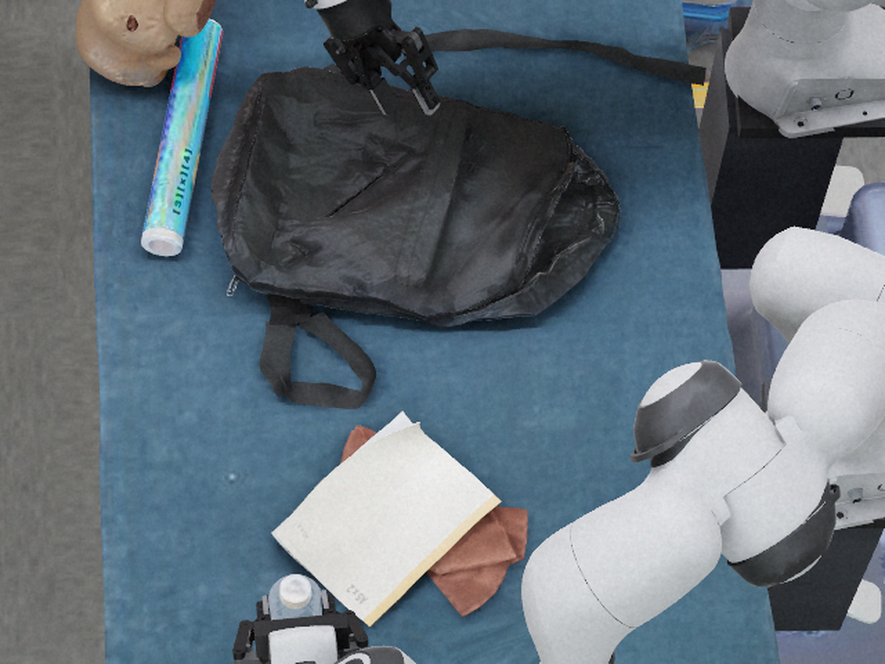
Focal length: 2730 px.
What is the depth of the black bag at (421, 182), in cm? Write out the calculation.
Physical span: about 40.7 cm
Edges: (237, 279), (540, 120)
Span in pixels = sqrt((540 - 237)^2 + (279 - 120)^2) = 342 px
Distance = focal length * physical span / span in pixels = 2730 * 40.7 / 342 = 324.9 cm
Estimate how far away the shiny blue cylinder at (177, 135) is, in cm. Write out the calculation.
Physical span: about 4.8 cm
Edges: (161, 132), (203, 140)
Span in pixels = sqrt((203 - 161)^2 + (140 - 132)^2) = 43 px
Distance = focal length * physical span / span in pixels = 2730 * 4.8 / 43 = 304.7 cm
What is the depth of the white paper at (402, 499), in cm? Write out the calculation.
Physical span: about 20.0 cm
Edges: (318, 580), (449, 455)
Span in pixels = sqrt((449 - 318)^2 + (580 - 455)^2) = 181 px
Distance = focal length * physical span / span in pixels = 2730 * 20.0 / 181 = 301.7 cm
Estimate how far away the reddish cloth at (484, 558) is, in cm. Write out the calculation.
Physical span: about 13.1 cm
Edges: (445, 597), (528, 516)
Span in pixels = sqrt((528 - 445)^2 + (597 - 516)^2) = 116 px
Distance = focal length * physical span / span in pixels = 2730 * 13.1 / 116 = 308.3 cm
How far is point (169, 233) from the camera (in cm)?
308.7
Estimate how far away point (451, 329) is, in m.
3.093
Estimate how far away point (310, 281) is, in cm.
305.9
